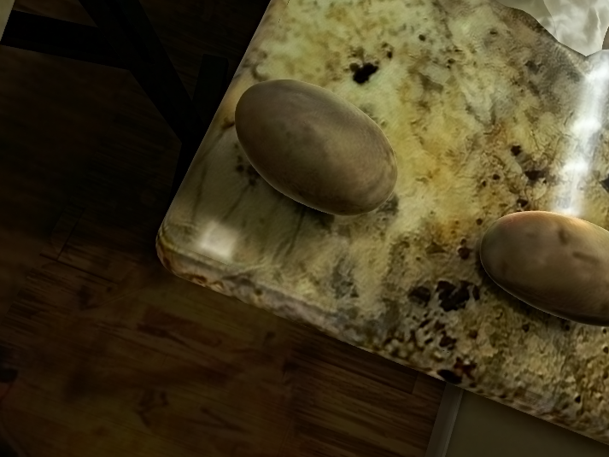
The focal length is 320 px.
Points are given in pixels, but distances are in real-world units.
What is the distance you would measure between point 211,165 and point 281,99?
63 mm

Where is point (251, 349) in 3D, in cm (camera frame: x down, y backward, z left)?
(39.7, -101.6, 16.4)

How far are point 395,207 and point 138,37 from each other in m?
0.432

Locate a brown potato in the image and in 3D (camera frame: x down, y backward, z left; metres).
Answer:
(336, 171), at (-0.023, -0.135, -0.015)

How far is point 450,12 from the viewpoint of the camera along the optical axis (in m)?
0.210

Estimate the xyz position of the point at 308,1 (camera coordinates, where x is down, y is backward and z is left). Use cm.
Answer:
(-13.7, -20.9, -0.5)

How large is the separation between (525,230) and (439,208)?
0.047 meters

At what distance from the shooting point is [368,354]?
3.320 ft

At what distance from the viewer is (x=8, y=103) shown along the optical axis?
1206 millimetres

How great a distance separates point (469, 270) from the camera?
0.559ft

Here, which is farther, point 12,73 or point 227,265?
point 12,73

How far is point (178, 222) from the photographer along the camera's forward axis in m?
0.176

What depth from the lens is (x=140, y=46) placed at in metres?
0.460

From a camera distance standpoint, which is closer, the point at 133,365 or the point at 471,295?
the point at 471,295

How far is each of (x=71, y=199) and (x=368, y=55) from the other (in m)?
1.219

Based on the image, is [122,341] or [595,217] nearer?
[595,217]

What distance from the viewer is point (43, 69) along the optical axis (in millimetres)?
1238

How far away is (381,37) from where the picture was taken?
0.671 feet
